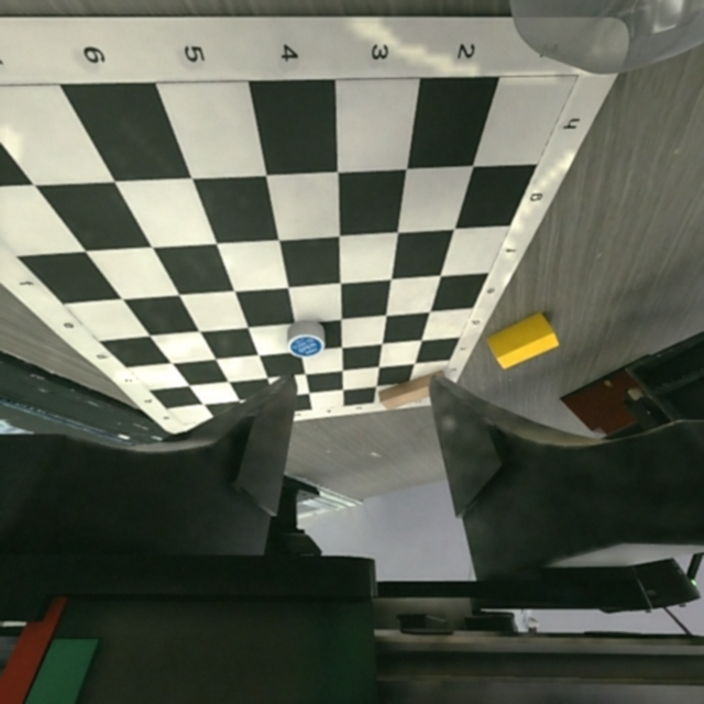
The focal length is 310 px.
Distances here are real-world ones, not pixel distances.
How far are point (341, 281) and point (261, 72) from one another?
0.381 ft

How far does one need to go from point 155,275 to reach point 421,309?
7.50 inches

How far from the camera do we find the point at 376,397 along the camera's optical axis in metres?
0.360

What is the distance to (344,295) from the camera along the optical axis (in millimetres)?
230

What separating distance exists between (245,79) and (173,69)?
28mm

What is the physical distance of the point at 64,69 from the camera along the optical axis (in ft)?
0.394

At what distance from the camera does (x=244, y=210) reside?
0.171m

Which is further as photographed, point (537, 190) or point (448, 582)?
point (537, 190)

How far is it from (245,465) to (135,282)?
173mm

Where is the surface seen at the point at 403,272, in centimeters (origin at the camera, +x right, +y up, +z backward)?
(3.6, 5.7, -22.0)

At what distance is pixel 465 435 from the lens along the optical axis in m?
0.103

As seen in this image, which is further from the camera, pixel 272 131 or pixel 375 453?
pixel 375 453

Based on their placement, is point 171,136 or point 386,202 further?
point 386,202

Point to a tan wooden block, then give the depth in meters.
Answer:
(417,387), 0.328 meters

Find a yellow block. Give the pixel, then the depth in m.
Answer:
(538, 336), 0.267 m

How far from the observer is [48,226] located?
16.5 centimetres

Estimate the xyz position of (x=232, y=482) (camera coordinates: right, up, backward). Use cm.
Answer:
(-3.2, -3.5, -8.2)

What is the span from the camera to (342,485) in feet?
2.135

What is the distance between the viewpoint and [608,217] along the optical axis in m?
0.207
